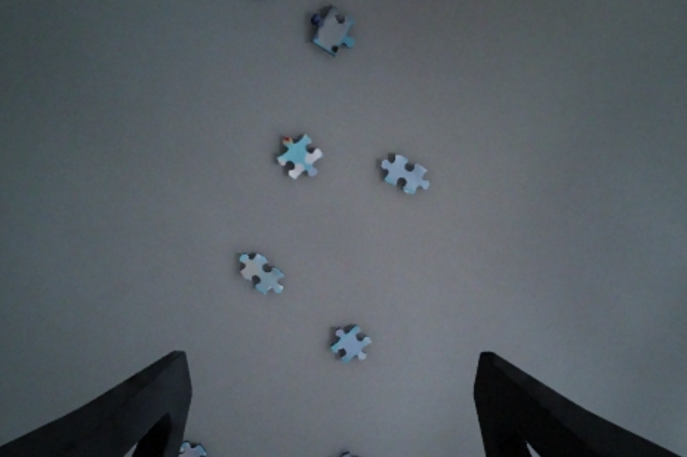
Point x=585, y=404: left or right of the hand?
Right
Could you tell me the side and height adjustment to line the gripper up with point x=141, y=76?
97 mm to the left and 53 mm up
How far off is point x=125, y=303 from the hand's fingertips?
Approximately 183 mm
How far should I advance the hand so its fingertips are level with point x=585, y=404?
Approximately 130 mm
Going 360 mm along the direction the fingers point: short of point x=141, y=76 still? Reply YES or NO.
NO
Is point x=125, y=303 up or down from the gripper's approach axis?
Down
